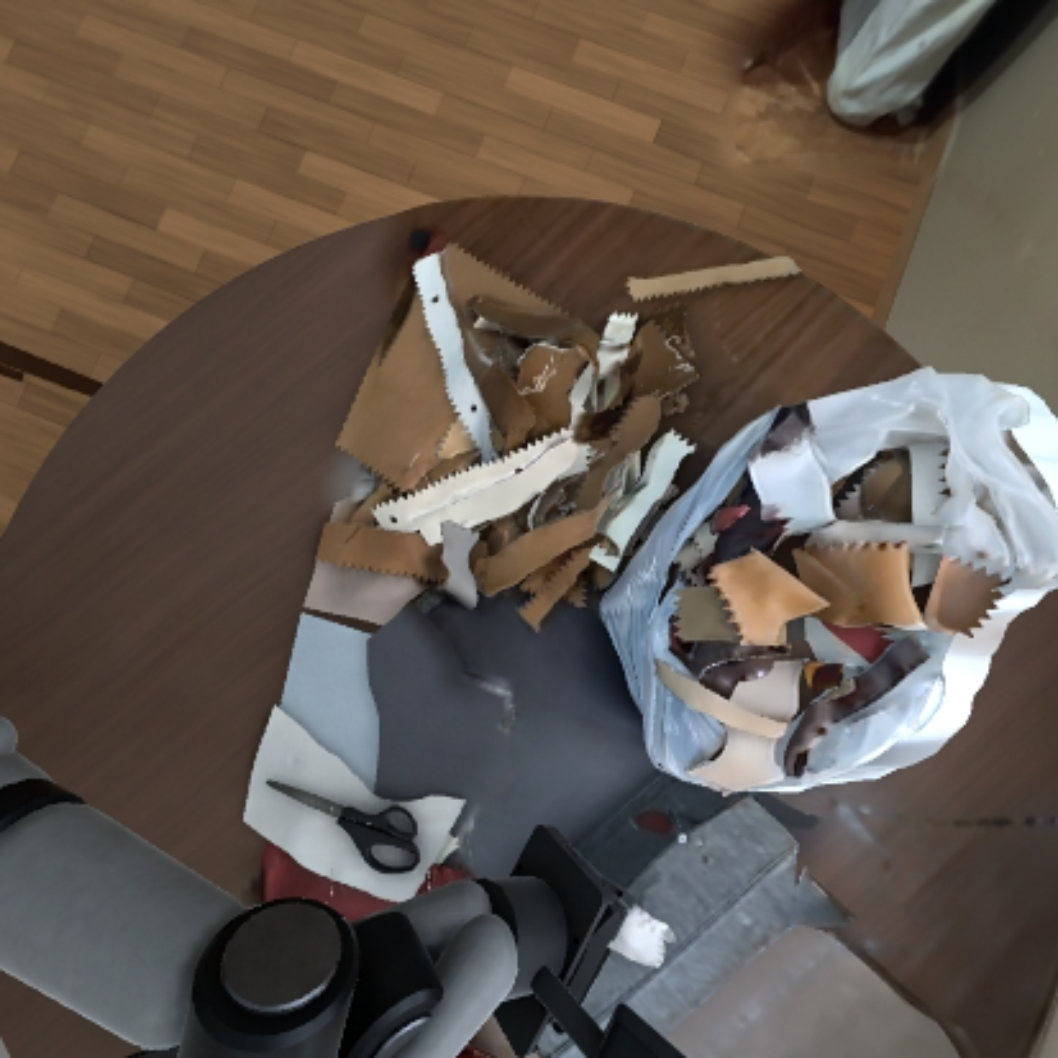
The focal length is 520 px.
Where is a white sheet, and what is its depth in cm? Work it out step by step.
Position in the image: (303, 762)
Edges: (253, 767), (442, 862)
Size in pixels = √((442 - 253)² + (862 - 767)²) = 212 px
Actual size ≈ 19.3 cm
Distance = focal length · actual size / size in pixels = 520 · 19.3 / 212 = 47.3 cm
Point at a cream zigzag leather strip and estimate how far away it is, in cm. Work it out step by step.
Position in the image: (423, 503)
Edges: (380, 525), (543, 454)
Size in pixels = √((543 - 380)² + (525 - 454)²) = 178 px
Actual size ≈ 16.8 cm
Distance = focal length · actual size / size in pixels = 520 · 16.8 / 178 = 49.1 cm
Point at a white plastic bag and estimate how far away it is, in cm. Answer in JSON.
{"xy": [874, 731], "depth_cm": 35.0}
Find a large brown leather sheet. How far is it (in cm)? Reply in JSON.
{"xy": [388, 439], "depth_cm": 50.5}
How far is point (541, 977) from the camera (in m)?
0.29
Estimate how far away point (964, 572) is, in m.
0.35
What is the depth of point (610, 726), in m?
0.48
